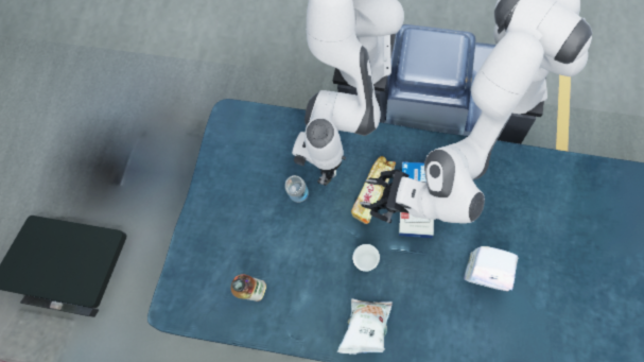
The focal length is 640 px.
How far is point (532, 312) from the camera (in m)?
1.789
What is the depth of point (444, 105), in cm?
208.5
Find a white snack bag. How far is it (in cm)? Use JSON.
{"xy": [368, 322], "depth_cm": 169.7}
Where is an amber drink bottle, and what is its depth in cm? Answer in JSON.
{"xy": [258, 289], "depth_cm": 173.8}
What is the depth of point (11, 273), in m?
2.536
